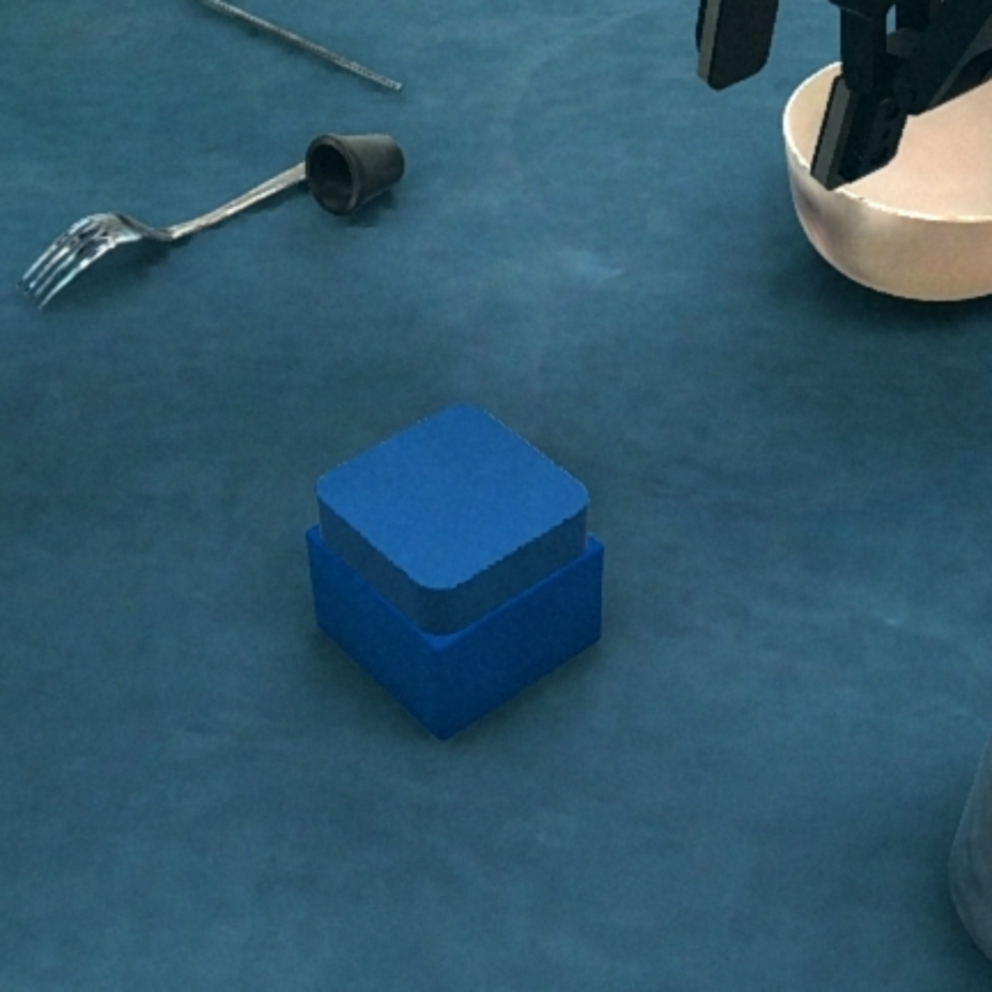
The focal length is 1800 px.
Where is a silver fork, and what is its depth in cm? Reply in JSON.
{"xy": [132, 228], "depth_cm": 68.1}
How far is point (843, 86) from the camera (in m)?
0.473
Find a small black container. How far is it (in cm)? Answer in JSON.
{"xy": [370, 168], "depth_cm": 70.1}
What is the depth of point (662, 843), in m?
0.490
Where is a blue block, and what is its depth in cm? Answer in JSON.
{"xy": [476, 600], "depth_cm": 49.1}
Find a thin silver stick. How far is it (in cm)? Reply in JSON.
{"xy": [276, 33], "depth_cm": 81.5}
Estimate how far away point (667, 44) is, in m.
0.813
